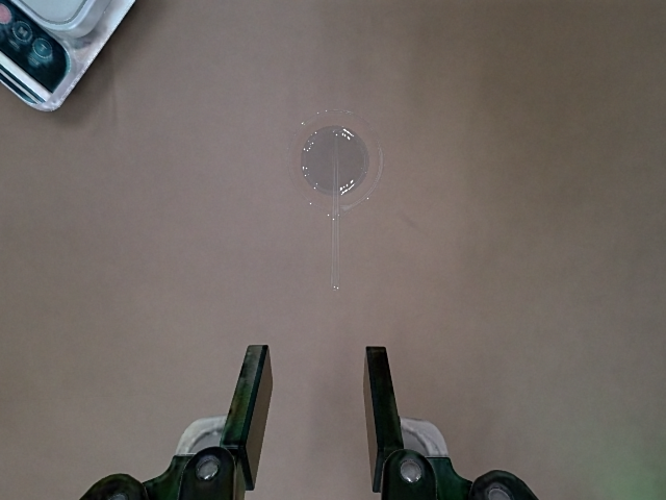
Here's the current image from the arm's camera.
Relative to the camera, pixel <28, 476> sits at a depth of 34.7cm.
Relative to the camera, pixel <147, 482> sits at a depth of 8.5cm.
Relative to the camera, the beaker at <314, 141> sits at a depth of 24.4cm.
Relative to the camera, the glass stirring rod at <335, 196> sits at a depth of 21.8cm.
Relative to the camera, pixel <380, 273> sits at a depth of 29.8cm.
Relative to the camera, pixel <645, 43> sits at a depth of 25.7cm.
The estimated distance from the beaker at <314, 141> to the glass stirring rod at <335, 196> is 5.1cm.
